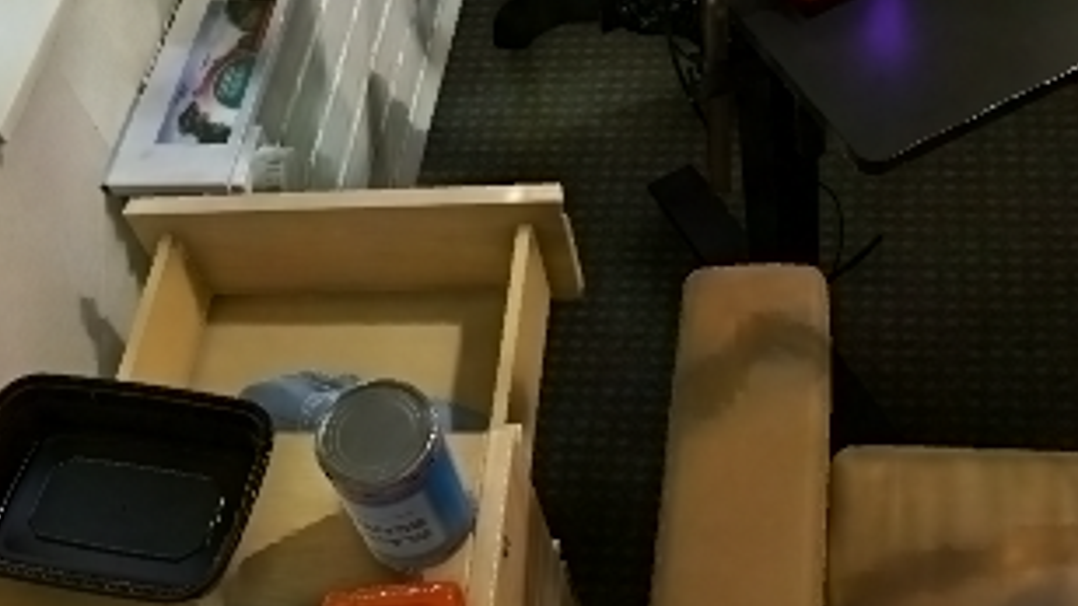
**Question:** Report the depth value at the blue can at (376, 460). Use cm. No need to be exact. Write numbers in words.
**Answer:** eighty-one centimetres

**Question:** how wide would u say the blue can at (376, 460) is
Use cm. No need to be exact. Write numbers in words.
**Answer:** seven centimetres

